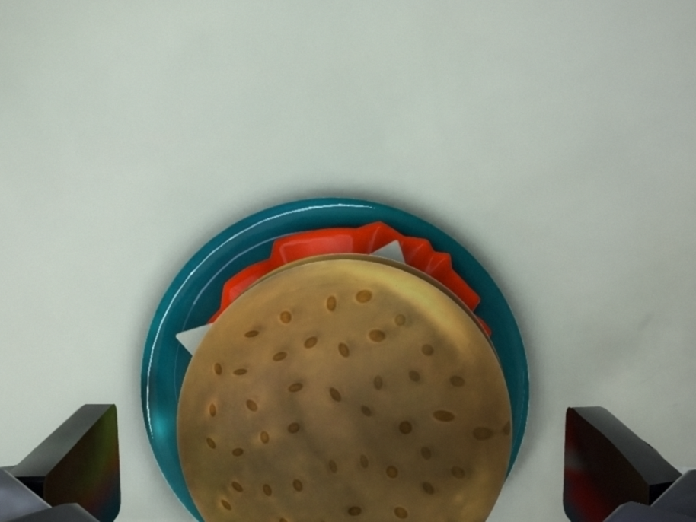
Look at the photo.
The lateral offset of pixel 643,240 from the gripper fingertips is 0.082 meters to the right.
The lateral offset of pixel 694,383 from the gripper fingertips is 0.097 meters to the right.
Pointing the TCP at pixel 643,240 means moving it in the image up.
